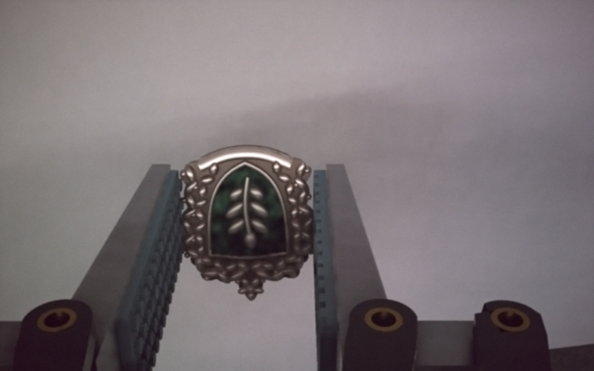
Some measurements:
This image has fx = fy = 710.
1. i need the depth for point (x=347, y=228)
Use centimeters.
About 14.8 centimeters.
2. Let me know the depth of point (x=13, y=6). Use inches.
Close to 9.4 inches.
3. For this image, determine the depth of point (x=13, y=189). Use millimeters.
Somewhere near 271 millimeters.
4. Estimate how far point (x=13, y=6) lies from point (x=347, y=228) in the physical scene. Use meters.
~0.156 meters
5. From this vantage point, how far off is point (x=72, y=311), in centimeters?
11.4 centimeters or so.
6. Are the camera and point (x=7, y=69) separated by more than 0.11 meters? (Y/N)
Y.
